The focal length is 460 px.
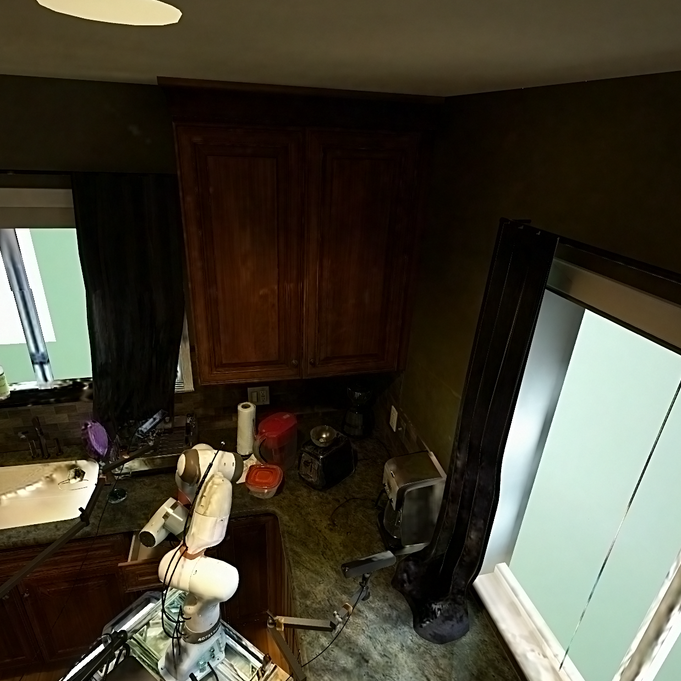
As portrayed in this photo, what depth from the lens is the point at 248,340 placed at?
6.274 feet

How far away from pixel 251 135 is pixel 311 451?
4.385ft

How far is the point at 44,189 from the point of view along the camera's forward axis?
1826 millimetres

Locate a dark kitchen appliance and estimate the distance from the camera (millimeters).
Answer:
[361,421], 2466 millimeters

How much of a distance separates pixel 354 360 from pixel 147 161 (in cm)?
121.9

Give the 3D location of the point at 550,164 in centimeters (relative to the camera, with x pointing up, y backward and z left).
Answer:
(44.9, -117.1, -53.8)

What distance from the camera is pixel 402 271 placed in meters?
1.95

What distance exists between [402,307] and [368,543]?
1.01m

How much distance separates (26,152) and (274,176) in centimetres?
100.3

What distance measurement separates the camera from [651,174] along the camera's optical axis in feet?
2.97

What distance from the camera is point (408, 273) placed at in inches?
77.77

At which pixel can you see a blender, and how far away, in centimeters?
(361, 387), 242.7 centimeters

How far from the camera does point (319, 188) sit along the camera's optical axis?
1.72 m

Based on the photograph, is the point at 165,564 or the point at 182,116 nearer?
the point at 165,564

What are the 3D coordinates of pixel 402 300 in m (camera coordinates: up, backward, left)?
(0.178, -2.009, -0.275)

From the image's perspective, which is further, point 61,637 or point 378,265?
point 61,637

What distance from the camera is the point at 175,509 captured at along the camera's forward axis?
5.567ft

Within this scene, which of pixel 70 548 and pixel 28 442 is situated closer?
pixel 70 548

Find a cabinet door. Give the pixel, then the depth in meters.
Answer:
(355, 279), 1.908 meters

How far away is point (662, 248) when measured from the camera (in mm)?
894

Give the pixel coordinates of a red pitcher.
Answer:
(274, 451)

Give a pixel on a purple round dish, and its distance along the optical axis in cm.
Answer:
(88, 428), 203.7 cm
